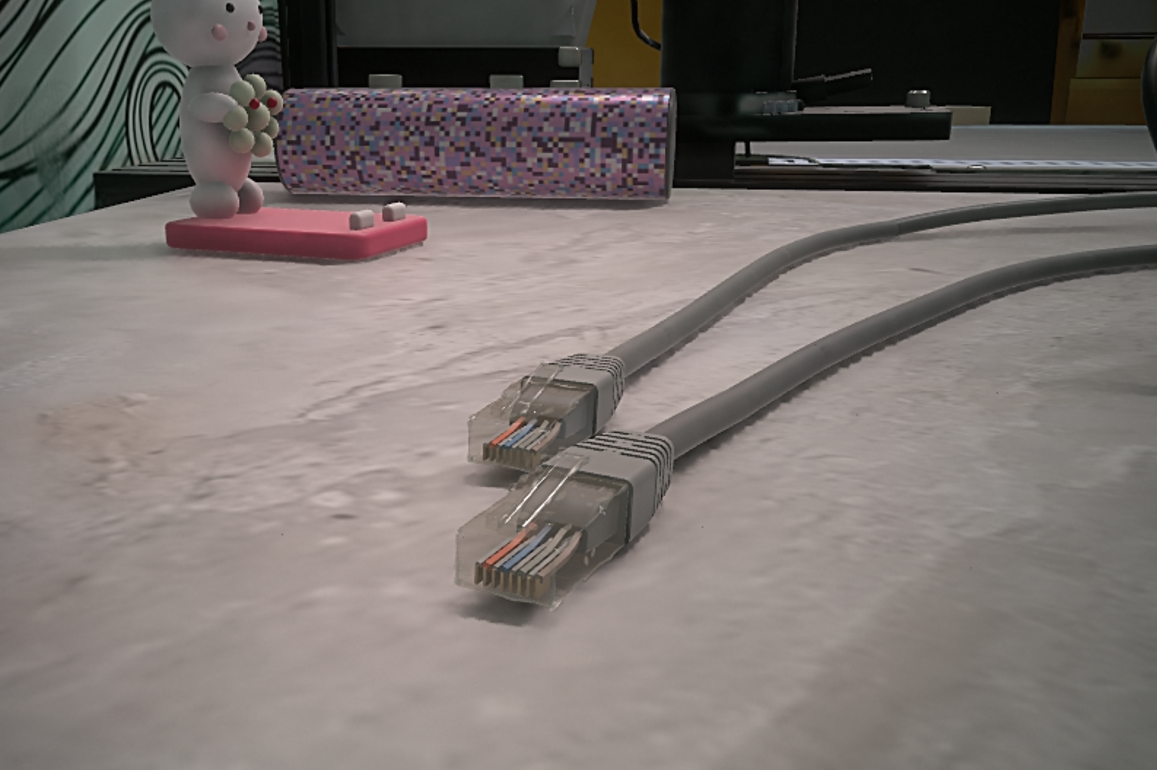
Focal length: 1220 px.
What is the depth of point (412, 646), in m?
0.12
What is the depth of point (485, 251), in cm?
37.4
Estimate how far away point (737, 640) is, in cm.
12.3
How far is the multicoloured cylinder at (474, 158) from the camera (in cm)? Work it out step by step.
True span ≈ 4.3 cm
Endpoints: (474, 89), (474, 196)
Apparent span = 196 - 89 = 107 px
Depth = focal length * true span / apparent span = 1220 * 4.3 / 107 = 49.0 cm
